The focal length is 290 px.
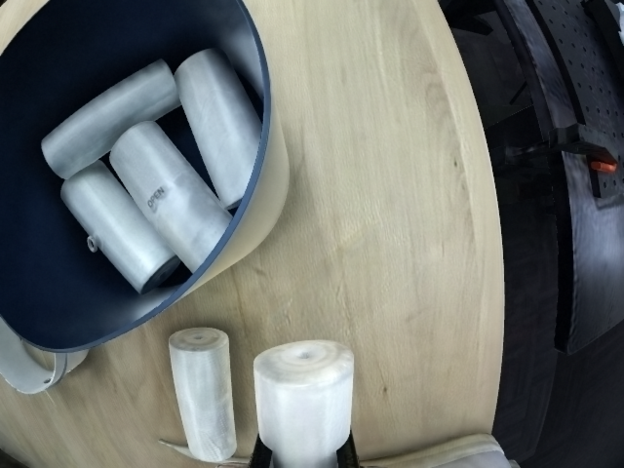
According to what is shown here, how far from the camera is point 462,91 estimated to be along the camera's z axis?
5.93 inches

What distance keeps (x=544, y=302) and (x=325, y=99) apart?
1501 mm

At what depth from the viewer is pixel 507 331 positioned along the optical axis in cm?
104.8

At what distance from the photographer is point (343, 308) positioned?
15.4cm

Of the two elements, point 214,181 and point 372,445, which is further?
point 372,445

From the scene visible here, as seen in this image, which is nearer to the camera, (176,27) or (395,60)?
(176,27)

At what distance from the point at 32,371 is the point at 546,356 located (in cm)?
182.6

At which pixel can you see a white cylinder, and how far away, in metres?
(315, 402), 0.072 metres

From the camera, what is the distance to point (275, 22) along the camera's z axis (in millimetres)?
147

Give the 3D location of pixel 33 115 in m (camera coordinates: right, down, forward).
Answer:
(-0.144, -0.061, 0.088)

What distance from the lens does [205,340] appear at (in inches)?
5.20

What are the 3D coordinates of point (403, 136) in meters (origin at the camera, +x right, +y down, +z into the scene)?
(0.052, -0.055, 0.151)

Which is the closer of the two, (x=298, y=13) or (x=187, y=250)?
(x=187, y=250)

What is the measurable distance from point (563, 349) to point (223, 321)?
305 mm

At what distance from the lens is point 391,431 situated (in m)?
0.158

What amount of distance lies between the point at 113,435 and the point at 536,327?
1.582 meters

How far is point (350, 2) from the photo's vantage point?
0.147m

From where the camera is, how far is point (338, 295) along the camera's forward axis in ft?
0.504
